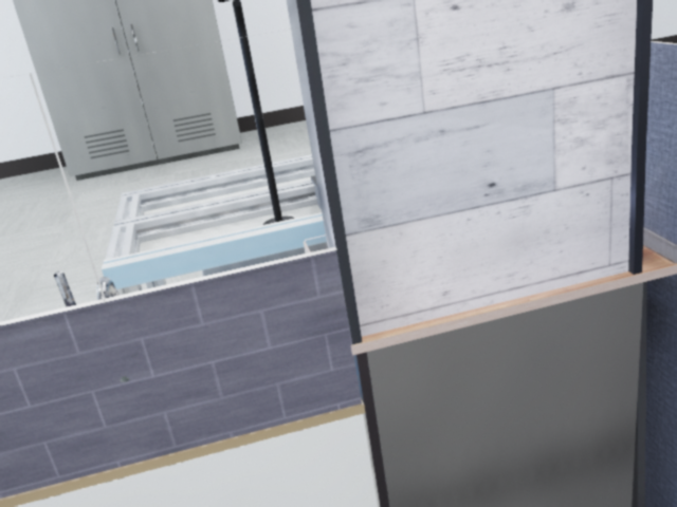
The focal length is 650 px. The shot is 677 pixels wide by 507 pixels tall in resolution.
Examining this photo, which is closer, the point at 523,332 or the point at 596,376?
the point at 523,332

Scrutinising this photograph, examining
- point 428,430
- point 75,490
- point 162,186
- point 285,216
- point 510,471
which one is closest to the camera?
point 75,490

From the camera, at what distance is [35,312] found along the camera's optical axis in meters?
2.137

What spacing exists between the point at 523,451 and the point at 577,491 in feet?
0.389

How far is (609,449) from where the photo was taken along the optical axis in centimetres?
83.4

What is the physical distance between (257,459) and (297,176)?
32.36 inches

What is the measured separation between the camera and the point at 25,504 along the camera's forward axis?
0.669 metres

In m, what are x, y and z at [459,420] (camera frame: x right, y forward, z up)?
(0.143, 0.760, -0.197)

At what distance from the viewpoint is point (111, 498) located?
0.689 meters

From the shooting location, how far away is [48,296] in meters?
2.242

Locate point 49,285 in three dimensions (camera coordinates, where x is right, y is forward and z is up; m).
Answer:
(-1.043, 2.328, -0.116)

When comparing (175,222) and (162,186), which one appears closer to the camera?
(175,222)

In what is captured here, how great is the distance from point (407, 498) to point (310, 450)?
151mm

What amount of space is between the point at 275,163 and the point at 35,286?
1.353 metres

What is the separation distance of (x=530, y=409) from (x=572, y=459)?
0.371ft

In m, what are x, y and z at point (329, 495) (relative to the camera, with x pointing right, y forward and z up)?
(-0.011, 0.756, -0.284)

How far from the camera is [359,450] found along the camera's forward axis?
0.741m

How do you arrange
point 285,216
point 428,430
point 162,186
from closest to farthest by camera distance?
point 428,430 → point 285,216 → point 162,186

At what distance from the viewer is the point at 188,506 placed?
71.6 centimetres

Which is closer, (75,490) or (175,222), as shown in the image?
(75,490)

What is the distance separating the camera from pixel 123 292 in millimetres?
1066

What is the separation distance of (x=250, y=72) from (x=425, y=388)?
604 millimetres

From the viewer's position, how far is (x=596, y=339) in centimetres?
76.1
